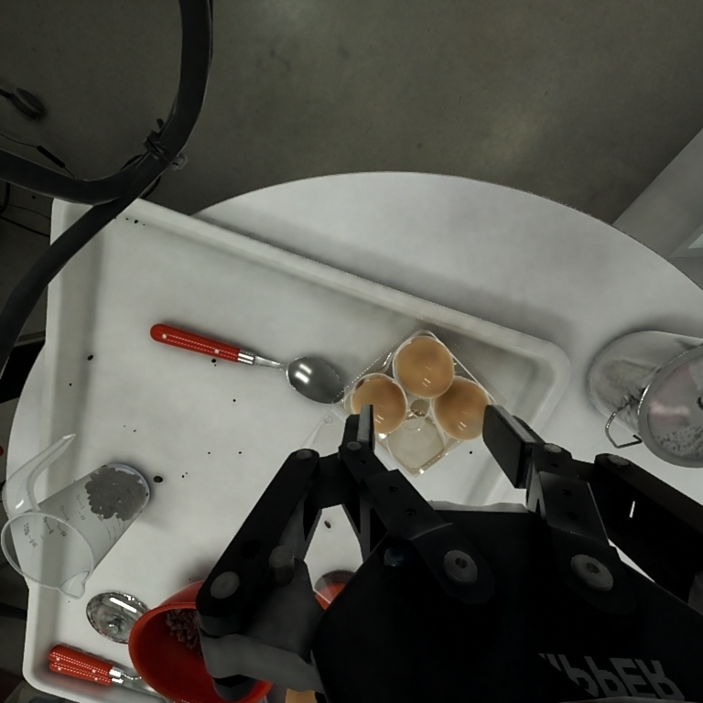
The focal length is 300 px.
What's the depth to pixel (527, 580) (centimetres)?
Approx. 6.7 centimetres.
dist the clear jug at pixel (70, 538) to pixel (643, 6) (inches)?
Approx. 60.9 inches.
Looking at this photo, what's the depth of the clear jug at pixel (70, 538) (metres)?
Approx. 0.306 metres.
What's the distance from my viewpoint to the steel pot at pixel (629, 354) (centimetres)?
Approx. 24.5 centimetres.
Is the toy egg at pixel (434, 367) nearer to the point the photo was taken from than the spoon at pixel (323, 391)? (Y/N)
Y.
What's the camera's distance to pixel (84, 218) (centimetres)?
Approx. 8.5 centimetres.
